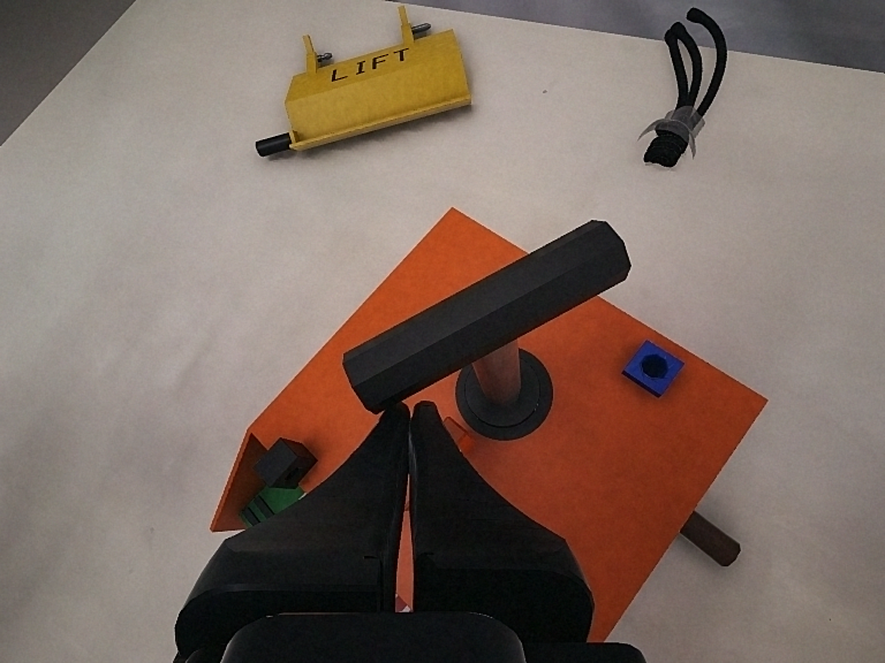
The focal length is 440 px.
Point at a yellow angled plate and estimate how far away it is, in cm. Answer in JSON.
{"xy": [408, 73], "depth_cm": 39.1}
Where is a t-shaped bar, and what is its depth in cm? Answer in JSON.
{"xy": [446, 327], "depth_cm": 10.8}
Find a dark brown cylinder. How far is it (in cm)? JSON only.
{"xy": [706, 535], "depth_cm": 22.5}
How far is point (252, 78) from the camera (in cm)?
46.9
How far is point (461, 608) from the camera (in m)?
0.055
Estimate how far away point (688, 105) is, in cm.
34.6
